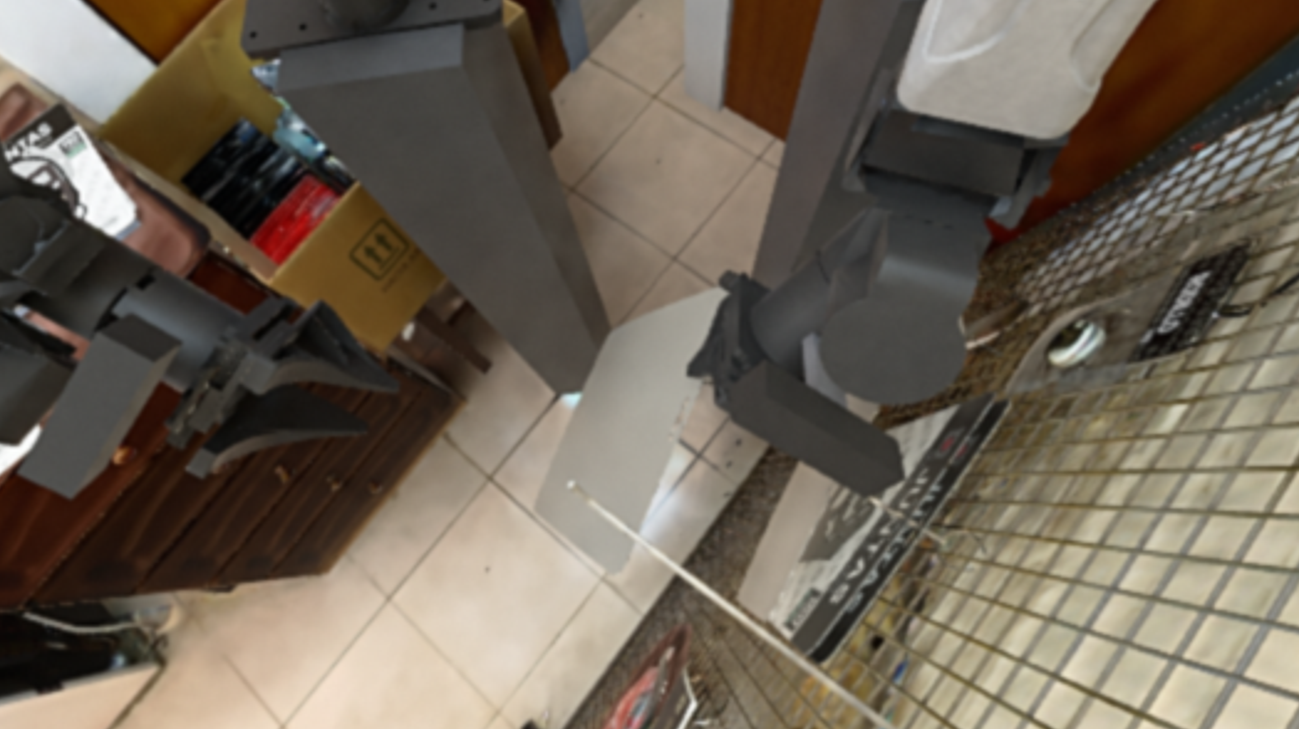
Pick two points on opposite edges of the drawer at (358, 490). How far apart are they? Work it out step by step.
Real size ≈ 47.1 cm
Opposite edges: (286, 577), (441, 392)
Size in the image = √((441 − 286)² + (577 − 392)²) = 241 px
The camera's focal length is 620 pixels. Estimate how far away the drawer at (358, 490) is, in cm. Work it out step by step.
Distance = focal length × real size / size in the image = 620 × 47.1 / 241 = 121.2 cm
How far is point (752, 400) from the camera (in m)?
0.295
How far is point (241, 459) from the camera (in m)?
0.903
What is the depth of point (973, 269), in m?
0.241
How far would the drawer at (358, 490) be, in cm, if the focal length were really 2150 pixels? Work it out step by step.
Distance = focal length × real size / size in the image = 2150 × 47.1 / 241 = 420.2 cm
